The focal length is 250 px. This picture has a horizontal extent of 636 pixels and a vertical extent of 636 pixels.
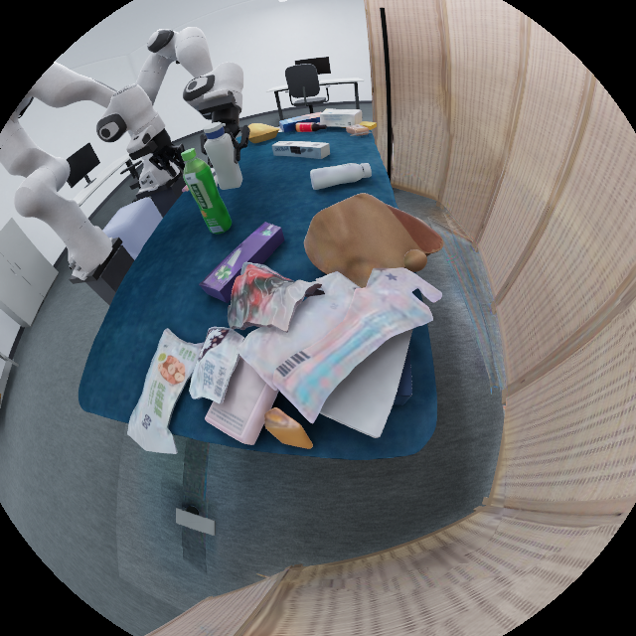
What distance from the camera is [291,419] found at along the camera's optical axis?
283 millimetres

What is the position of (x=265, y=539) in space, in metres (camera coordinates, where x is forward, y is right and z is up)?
(0.747, -0.214, -0.909)

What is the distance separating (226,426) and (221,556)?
1046 millimetres

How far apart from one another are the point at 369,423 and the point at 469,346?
110.2 cm

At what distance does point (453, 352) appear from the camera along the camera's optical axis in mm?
1094

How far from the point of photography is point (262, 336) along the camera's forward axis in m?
0.296

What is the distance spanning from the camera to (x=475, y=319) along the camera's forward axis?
1.167 meters

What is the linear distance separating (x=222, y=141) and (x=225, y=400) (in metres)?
0.554

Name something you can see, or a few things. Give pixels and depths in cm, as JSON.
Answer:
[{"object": "white bottle", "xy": [221, 149], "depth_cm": 48.2}]

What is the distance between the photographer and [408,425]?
0.945 feet

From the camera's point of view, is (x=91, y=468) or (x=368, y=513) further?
(x=91, y=468)

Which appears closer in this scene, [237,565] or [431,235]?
[431,235]

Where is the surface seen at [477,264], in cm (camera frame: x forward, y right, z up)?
(136.2, 100.9, 33.6)

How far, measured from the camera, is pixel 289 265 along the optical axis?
463 millimetres

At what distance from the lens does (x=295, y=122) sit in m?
0.938

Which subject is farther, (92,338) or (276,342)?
(92,338)

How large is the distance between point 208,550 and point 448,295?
1760mm

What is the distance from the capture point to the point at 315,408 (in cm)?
23.2
